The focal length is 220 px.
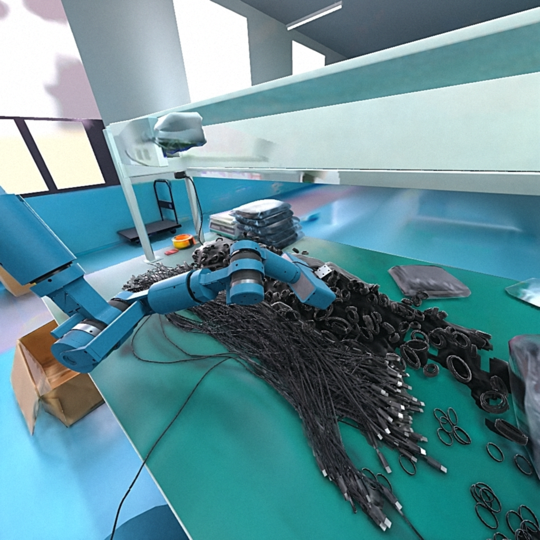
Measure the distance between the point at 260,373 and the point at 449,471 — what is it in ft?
1.271

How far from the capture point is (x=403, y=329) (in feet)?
2.190

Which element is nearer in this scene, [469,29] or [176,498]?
[469,29]

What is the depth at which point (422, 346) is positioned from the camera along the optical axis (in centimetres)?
60.9

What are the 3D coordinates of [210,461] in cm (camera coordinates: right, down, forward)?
(-11.0, 35.5, 41.7)

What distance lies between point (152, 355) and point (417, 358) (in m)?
0.711

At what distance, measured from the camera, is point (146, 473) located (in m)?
0.996

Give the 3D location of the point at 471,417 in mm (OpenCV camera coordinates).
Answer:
(412, 302, 459)

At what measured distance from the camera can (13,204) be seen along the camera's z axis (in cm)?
33.7

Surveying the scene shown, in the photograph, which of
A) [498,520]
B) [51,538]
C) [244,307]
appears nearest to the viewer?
[498,520]

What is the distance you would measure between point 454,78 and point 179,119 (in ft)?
2.081

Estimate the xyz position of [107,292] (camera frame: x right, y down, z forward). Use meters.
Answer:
(-0.685, 0.094, 0.946)

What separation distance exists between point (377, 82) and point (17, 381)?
2.126 metres

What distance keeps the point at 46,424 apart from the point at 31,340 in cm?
56.7

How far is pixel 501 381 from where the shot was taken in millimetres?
505

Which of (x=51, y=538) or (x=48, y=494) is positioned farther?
(x=48, y=494)

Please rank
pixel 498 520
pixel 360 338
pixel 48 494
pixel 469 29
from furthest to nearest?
1. pixel 48 494
2. pixel 360 338
3. pixel 498 520
4. pixel 469 29

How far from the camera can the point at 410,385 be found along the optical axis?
526 millimetres

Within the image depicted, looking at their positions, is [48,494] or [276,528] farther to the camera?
[48,494]

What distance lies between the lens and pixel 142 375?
58.6cm

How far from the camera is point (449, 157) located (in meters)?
0.543

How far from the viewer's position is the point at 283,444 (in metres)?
0.434

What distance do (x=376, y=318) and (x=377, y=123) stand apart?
536mm
